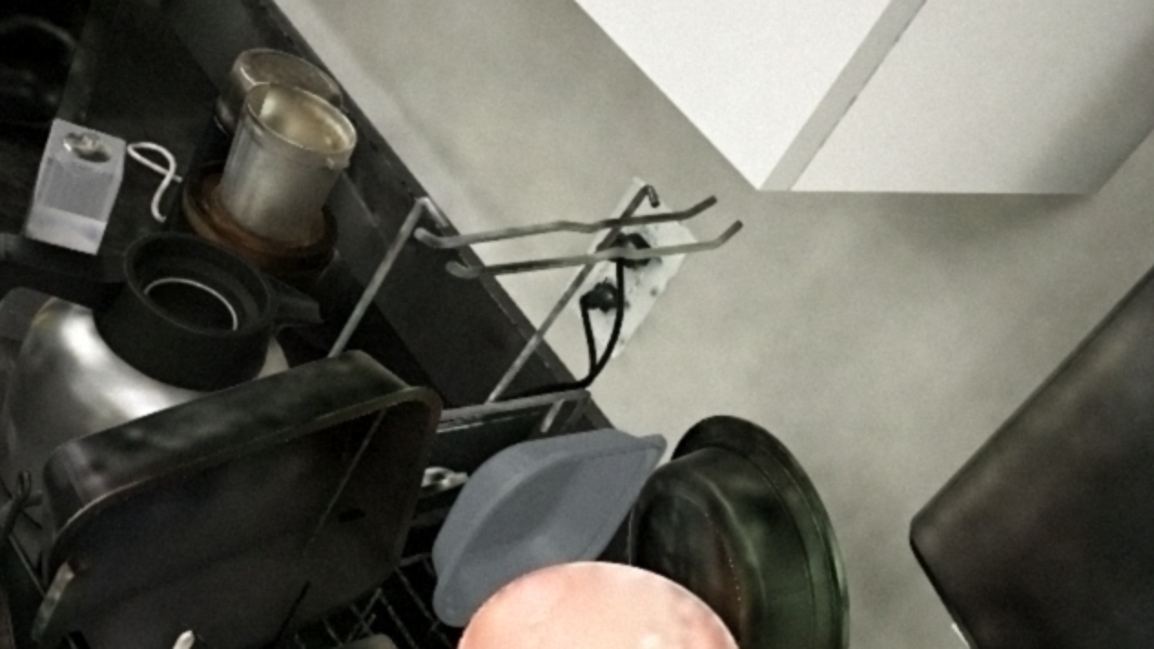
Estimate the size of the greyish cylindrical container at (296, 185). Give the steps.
Actual size ≈ 10.5 cm
Opposite edges: (262, 235), (309, 92)
Size in the image = √((309 - 262)² + (235 - 92)²) = 151 px
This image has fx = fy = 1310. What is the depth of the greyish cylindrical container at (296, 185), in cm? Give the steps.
Distance = focal length × actual size / size in the image = 1310 × 10.5 / 151 = 91.1 cm
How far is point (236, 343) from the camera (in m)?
0.744
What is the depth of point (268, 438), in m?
0.582
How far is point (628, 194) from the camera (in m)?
0.934
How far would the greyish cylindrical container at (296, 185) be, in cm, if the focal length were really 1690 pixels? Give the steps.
Distance = focal length × actual size / size in the image = 1690 × 10.5 / 151 = 117.5 cm
